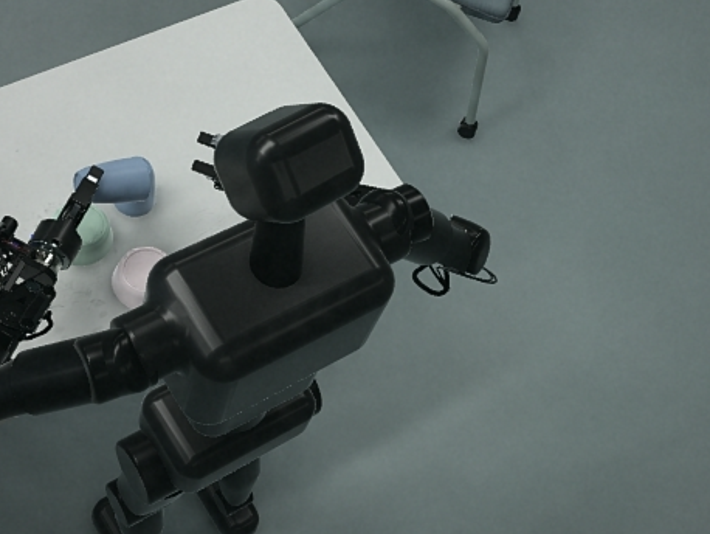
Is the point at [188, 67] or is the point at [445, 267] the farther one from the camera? the point at [188, 67]
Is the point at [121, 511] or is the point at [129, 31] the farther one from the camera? the point at [129, 31]
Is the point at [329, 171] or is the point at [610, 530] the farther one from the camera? the point at [610, 530]
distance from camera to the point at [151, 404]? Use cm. 204 cm
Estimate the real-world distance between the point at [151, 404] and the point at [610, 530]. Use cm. 141 cm
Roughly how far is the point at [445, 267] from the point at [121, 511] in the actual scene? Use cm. 88 cm
